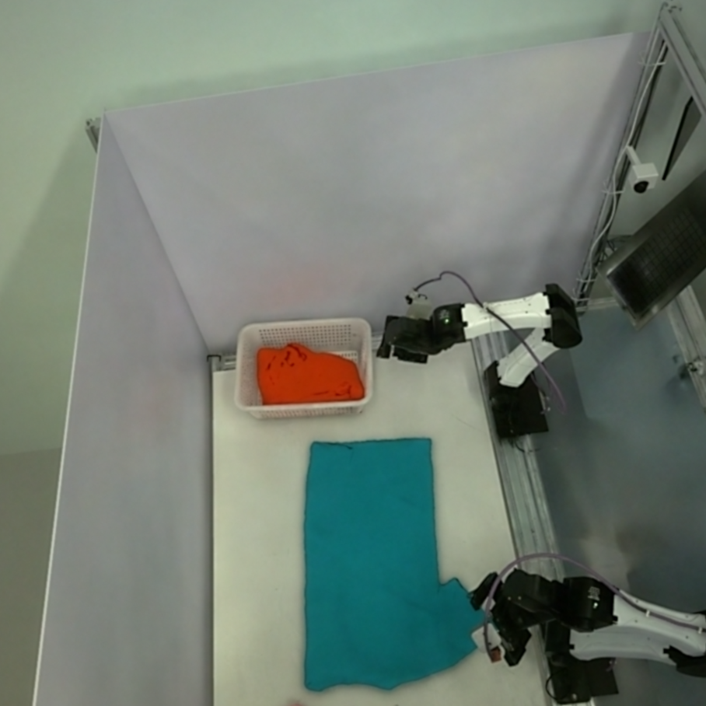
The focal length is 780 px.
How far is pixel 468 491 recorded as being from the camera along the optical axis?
1896mm

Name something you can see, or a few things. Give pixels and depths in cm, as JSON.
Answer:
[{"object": "white basket", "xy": [365, 344], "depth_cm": 203.7}]

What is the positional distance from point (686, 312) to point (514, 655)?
1.13 m

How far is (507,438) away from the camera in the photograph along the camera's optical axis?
6.385 ft

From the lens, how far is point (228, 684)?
5.575ft

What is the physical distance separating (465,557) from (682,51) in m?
1.13

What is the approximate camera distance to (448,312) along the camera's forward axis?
1676mm

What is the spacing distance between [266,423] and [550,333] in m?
0.77

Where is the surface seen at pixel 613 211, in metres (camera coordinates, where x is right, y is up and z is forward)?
(0.596, 0.322, 1.809)

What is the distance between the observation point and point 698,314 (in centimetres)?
211.5

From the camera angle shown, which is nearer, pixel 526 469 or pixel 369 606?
pixel 369 606

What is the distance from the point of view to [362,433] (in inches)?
78.65

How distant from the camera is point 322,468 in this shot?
6.336ft

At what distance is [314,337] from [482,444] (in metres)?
0.52

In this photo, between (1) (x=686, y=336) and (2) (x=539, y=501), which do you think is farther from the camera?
(1) (x=686, y=336)

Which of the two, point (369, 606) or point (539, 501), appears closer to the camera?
point (369, 606)

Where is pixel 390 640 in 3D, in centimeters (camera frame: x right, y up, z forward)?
(8.3, -63.3, 172.4)

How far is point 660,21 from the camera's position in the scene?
4.552 feet
